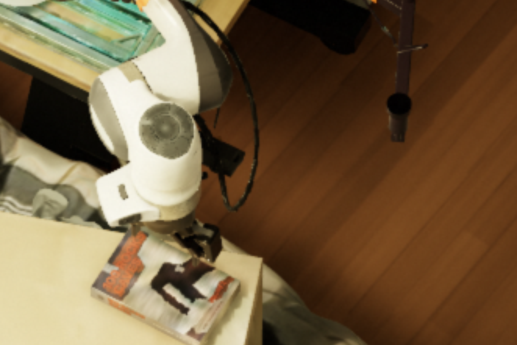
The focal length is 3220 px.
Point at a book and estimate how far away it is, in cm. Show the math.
Pixel: (199, 303)
Edges: (108, 259), (221, 317)
Apparent size = sqrt((221 - 108)^2 + (317 - 259)^2) = 127 px
Real size: about 17.4 cm
Distance from the camera = focal length * real size / apparent size = 3220 * 17.4 / 127 = 441.2 cm
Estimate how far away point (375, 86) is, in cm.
573.1
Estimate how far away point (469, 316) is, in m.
5.52
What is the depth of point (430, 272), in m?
5.56
